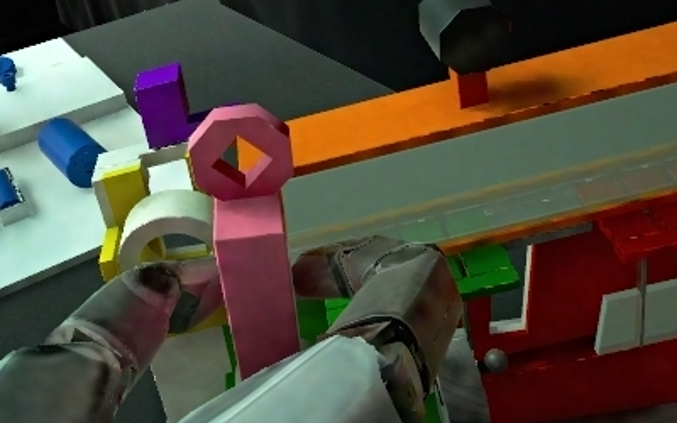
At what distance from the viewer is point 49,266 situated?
1.335 feet

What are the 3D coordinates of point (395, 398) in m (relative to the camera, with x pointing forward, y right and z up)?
(0.117, 0.009, -0.030)

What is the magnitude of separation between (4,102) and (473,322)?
452 millimetres

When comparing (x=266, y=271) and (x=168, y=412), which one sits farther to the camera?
(x=168, y=412)

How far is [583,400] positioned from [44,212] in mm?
340

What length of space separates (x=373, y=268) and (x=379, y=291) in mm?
25

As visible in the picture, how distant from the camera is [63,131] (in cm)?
47.5

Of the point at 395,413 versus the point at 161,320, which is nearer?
the point at 395,413

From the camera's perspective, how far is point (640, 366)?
0.942ft

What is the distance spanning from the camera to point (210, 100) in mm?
579

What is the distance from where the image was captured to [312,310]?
0.28 meters

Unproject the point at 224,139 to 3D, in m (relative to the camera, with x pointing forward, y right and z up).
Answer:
(0.173, -0.029, 0.018)

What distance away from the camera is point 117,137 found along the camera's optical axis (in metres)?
0.53

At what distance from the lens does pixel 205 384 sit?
29.5 centimetres

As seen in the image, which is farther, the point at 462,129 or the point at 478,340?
the point at 478,340

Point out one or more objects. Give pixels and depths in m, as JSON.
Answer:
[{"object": "thick blue cylinder", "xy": [66, 134], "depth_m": 0.471}]

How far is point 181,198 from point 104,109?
0.36m

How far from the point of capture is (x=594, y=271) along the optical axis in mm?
286
